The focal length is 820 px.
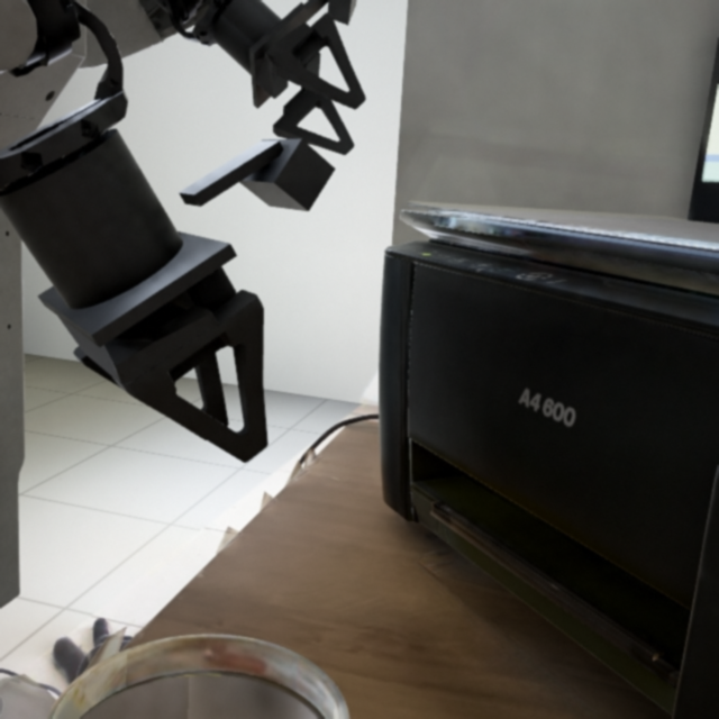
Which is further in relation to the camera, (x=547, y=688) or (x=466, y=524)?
(x=466, y=524)

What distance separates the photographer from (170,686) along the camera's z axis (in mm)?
270

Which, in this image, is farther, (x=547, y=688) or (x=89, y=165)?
(x=547, y=688)

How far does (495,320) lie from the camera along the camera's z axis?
0.386 meters

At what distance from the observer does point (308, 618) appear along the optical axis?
1.327 feet

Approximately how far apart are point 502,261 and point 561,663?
198mm

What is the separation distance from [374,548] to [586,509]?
0.575 ft

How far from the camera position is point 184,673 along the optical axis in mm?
271

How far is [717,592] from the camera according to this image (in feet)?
0.776

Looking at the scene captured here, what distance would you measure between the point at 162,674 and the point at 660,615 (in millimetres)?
210

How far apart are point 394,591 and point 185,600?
11.0 cm

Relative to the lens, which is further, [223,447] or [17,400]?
[17,400]

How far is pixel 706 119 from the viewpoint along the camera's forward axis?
593 mm

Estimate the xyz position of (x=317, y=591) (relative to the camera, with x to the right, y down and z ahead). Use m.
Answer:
(-0.022, 0.123, 0.431)

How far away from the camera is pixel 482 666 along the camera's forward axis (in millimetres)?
375

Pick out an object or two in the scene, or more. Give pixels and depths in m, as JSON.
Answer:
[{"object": "narrow tape roll", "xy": [121, 667], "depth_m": 0.259}]

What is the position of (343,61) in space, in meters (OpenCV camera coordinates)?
(-0.014, -0.258, 0.706)

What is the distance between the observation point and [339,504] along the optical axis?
546 mm
